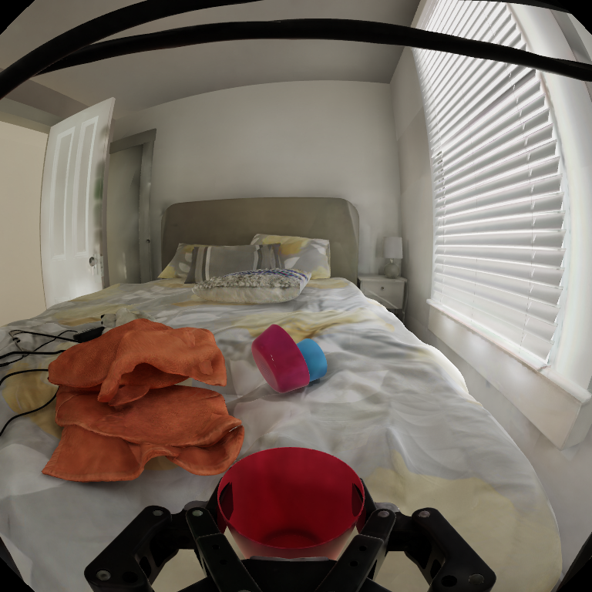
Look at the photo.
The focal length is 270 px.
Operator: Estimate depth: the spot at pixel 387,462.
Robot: roughly 8.6 inches
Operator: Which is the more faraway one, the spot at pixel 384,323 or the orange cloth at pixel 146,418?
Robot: the spot at pixel 384,323
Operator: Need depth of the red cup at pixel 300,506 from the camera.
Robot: roughly 6.1 inches
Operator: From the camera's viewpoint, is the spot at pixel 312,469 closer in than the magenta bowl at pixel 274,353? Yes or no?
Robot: yes
